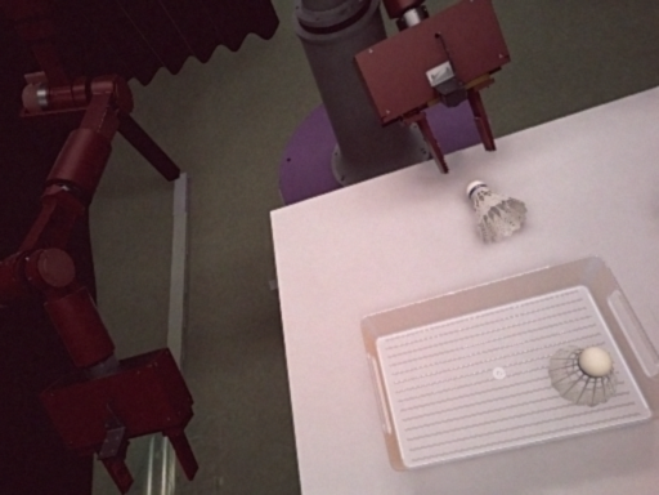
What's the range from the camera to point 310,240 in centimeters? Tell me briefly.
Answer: Point 310,240 is at a depth of 62.4 cm.
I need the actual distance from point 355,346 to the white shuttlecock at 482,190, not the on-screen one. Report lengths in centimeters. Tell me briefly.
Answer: Going straight from point 355,346 to the white shuttlecock at 482,190 covers 25.1 cm.
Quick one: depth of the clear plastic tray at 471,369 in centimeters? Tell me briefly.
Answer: The range from the camera to the clear plastic tray at 471,369 is 48.0 cm.
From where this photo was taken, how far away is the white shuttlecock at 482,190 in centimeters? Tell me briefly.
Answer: Measured from the camera, the white shuttlecock at 482,190 is 55.2 cm away.
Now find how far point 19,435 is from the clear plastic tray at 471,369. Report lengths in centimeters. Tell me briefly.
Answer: Straight-line distance, the clear plastic tray at 471,369 to point 19,435: 116.2 cm.
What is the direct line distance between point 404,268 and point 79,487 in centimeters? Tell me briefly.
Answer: Measured in 3D, the distance from point 404,268 to point 79,487 is 119.7 cm.
